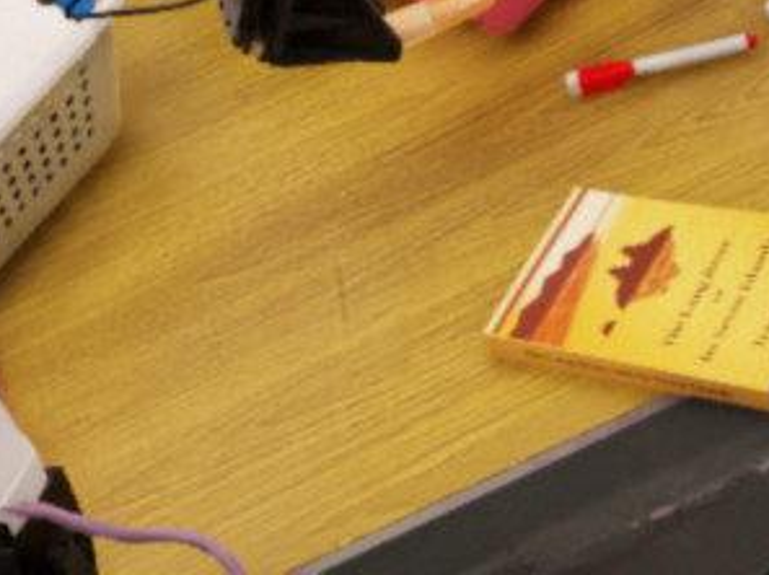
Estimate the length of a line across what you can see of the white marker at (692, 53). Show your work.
Real size ≈ 7.1 cm
Opposite edges: (634, 67), (755, 40)
Size in the image = √((755 − 634)² + (67 − 40)²) = 124 px
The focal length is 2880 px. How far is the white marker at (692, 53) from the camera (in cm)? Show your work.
Distance from the camera = focal length × real size ÷ size in the image = 2880 × 7.1 ÷ 124 = 164.9 cm
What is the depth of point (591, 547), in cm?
139.6
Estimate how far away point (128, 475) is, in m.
1.55
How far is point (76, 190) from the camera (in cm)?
176.6
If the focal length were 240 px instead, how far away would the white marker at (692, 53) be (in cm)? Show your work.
Distance from the camera = focal length × real size ÷ size in the image = 240 × 7.1 ÷ 124 = 13.7 cm
